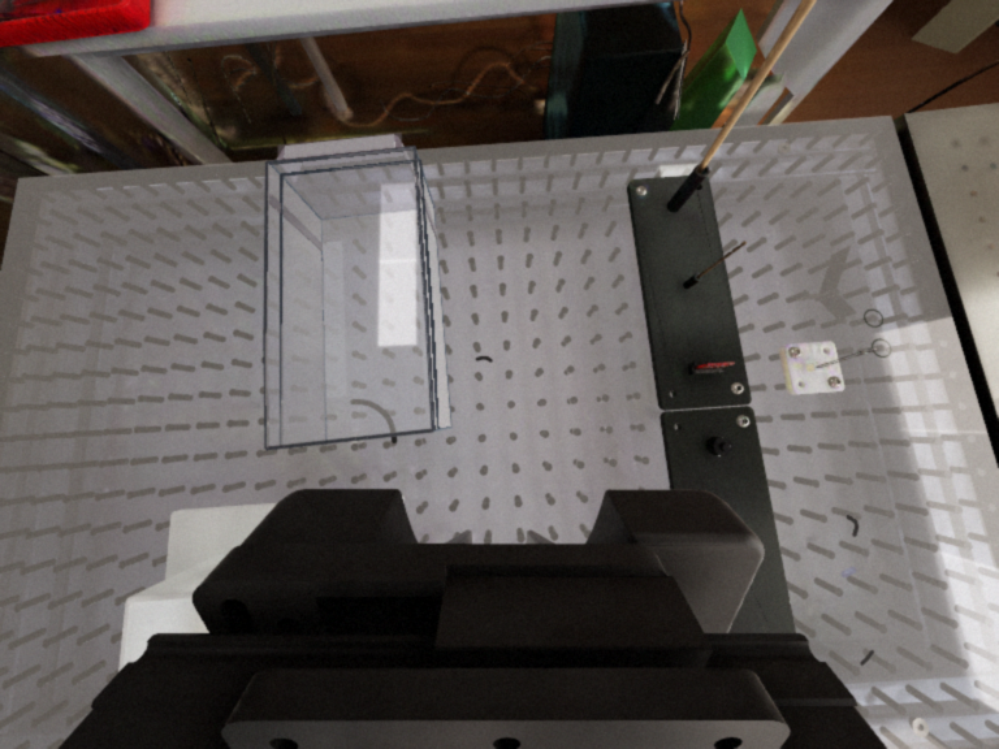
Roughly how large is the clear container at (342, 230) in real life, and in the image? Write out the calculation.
True span ~ 21.3 cm
Edge pixels: (335, 139), (358, 440)
Span in the image = sqrt((358 - 335)**2 + (440 - 139)**2) = 302 px
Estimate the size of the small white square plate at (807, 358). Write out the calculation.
True span ~ 4.2 cm
Edge pixels: (783, 369), (840, 365)
Span in the image = sqrt((840 - 783)**2 + (369 - 365)**2) = 57 px
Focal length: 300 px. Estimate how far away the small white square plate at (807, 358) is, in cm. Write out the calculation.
Depth = focal length * true span / span in the image = 300 * 4.2 / 57 = 22.1 cm
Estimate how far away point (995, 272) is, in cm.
25.1
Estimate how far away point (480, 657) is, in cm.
3.2
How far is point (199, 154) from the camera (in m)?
0.564
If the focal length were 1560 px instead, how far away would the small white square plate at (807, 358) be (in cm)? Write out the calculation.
Depth = focal length * true span / span in the image = 1560 * 4.2 / 57 = 114.9 cm
